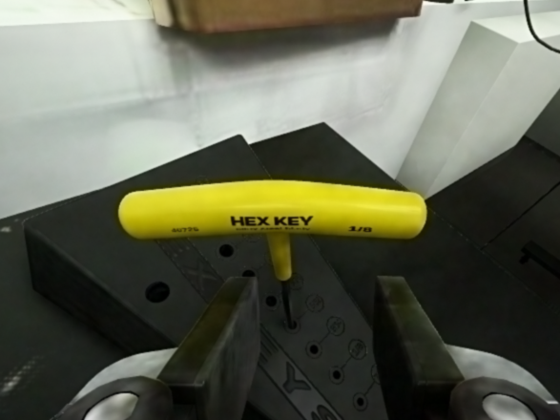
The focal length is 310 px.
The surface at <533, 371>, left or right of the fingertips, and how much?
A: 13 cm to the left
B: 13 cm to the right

B: 13 cm to the right

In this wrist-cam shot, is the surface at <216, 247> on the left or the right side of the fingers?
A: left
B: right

A: left

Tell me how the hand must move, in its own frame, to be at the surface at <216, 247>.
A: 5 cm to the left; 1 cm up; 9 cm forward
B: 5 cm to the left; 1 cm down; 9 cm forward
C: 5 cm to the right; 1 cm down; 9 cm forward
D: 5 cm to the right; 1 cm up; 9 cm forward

B: 5 cm to the left; 1 cm down; 9 cm forward

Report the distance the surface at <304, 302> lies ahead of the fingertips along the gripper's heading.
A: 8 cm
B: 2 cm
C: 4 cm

A: 8 cm

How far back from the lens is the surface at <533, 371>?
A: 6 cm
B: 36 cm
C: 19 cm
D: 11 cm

C: 19 cm

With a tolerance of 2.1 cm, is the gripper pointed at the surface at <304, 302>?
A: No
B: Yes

A: No

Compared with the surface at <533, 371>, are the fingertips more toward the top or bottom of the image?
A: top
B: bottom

A: top

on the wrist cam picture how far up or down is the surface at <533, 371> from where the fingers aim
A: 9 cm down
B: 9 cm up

A: 9 cm down

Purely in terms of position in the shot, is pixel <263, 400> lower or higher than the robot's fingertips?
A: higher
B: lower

B: lower

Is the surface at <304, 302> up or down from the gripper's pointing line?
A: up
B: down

B: down

